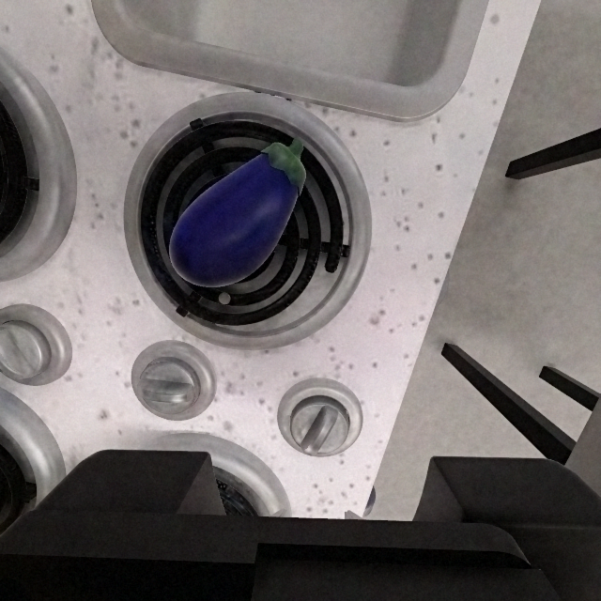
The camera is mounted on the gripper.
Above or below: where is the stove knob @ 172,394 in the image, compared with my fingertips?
above
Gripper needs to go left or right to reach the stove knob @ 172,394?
left
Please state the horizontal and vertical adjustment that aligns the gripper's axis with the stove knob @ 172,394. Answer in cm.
8.2 cm to the left; 3.4 cm up
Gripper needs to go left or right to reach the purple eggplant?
left
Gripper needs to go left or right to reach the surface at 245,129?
left
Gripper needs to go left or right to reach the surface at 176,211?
left
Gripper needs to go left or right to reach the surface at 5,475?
left
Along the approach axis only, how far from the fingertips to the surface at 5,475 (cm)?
approximately 4.4 cm
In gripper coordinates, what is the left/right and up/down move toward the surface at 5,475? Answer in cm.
19.9 cm to the left; 2.8 cm down
